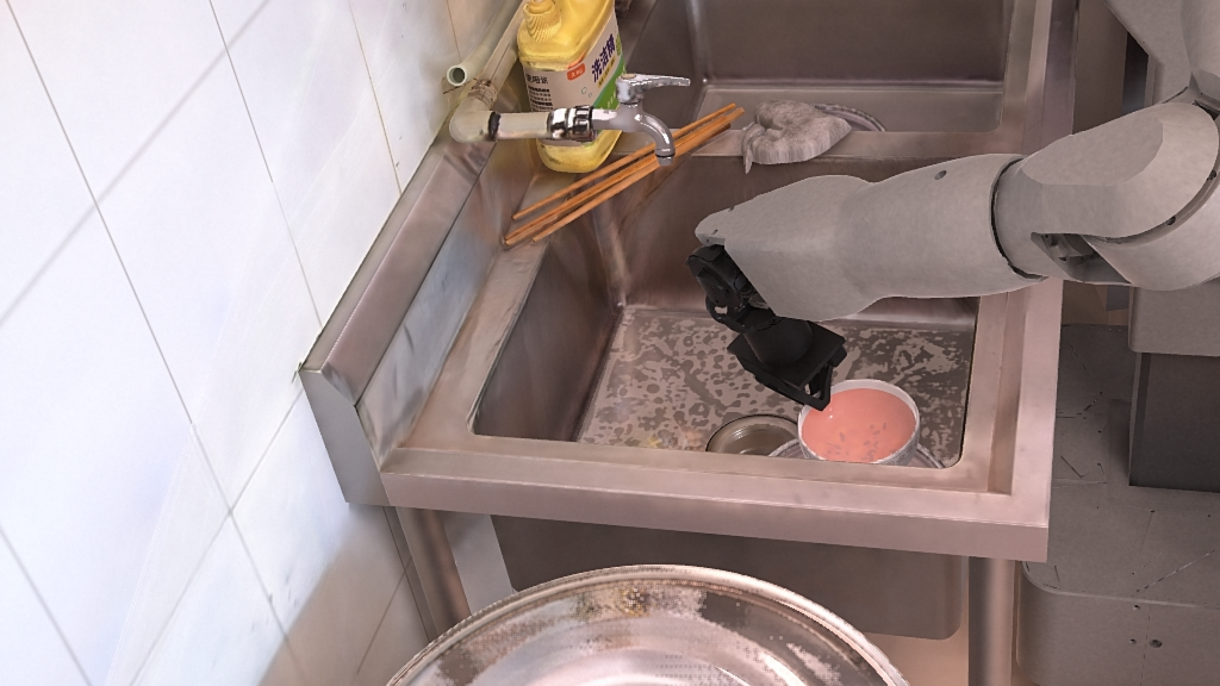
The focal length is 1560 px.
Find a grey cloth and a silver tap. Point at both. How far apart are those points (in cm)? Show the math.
Grey cloth: pixel (795, 138), depth ≈ 166.8 cm
Silver tap: pixel (634, 120), depth ≈ 148.9 cm
Gap across the image ≈ 17.5 cm
Depth gap = 166.8 − 148.9 = 17.9 cm
Distance = √(gap across the image² + depth gap²) = √(17.5² + 17.9²) = 25.0 cm
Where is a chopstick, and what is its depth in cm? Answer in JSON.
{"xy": [646, 170], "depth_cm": 168.6}
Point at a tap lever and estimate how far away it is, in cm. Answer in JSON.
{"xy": [637, 83], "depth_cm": 147.0}
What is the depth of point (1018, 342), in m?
1.394
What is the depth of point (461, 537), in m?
1.709
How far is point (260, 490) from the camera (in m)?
1.278
